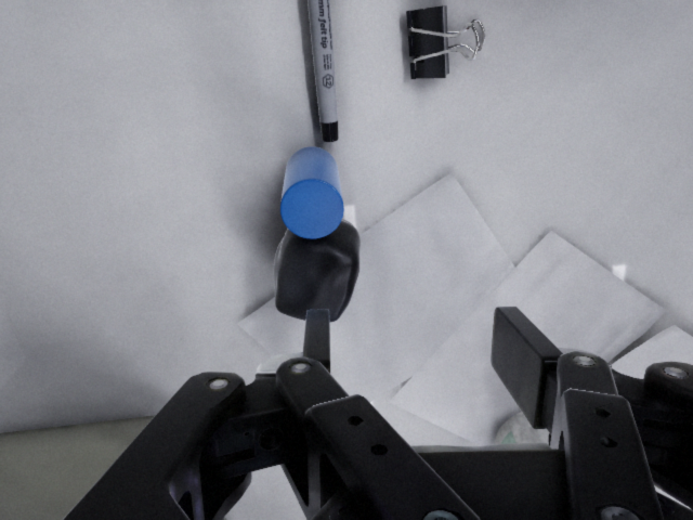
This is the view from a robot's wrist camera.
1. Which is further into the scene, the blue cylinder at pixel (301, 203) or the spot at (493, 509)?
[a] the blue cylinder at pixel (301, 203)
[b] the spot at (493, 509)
a
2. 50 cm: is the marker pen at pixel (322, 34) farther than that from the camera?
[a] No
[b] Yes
a
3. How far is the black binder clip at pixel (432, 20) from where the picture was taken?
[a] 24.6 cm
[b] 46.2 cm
a
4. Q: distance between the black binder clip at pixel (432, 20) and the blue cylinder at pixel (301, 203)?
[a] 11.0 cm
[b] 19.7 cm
a
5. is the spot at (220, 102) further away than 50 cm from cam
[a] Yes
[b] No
b
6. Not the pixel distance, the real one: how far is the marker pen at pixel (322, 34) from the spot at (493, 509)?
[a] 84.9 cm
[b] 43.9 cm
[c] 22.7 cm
c
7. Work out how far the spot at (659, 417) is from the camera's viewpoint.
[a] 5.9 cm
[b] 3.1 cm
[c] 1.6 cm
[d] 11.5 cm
d
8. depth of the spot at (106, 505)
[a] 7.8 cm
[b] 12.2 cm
a
